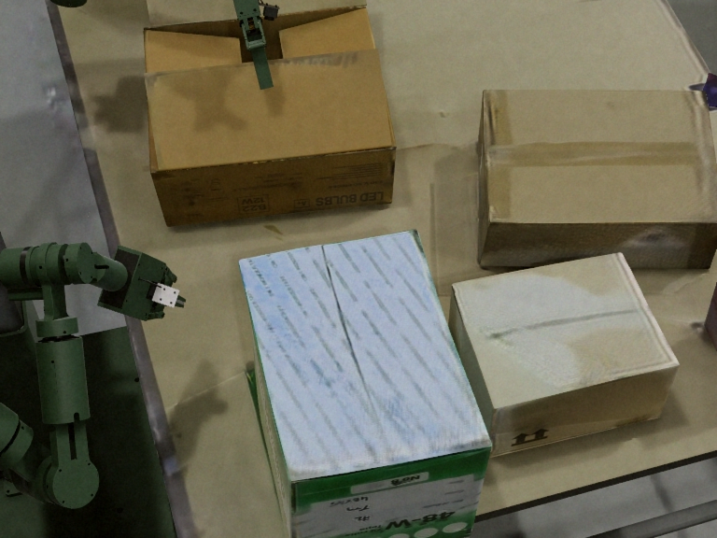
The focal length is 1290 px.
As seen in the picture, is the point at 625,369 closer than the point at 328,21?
Yes

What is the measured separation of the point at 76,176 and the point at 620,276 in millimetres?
1941

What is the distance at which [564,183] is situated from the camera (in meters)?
2.236

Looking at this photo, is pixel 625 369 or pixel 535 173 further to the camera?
pixel 535 173

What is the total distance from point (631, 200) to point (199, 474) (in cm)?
86.2

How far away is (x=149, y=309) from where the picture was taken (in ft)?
6.292

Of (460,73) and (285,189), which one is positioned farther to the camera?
(460,73)

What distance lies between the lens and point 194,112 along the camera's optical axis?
7.378 ft

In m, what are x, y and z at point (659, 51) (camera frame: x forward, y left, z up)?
(2.617, -0.610, 0.440)

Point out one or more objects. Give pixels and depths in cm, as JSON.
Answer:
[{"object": "cream cardboard box", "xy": [548, 337], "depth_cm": 202.7}]

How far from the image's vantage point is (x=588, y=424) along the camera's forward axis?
6.805 ft

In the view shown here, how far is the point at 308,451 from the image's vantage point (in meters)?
1.744

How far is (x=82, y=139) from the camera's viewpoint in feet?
8.184

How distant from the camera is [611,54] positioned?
8.574 ft

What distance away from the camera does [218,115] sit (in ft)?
7.385

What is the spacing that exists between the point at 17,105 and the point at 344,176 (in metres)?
1.767

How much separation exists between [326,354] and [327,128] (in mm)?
558

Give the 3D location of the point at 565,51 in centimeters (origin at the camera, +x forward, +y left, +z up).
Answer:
(261.9, -41.9, 44.0)
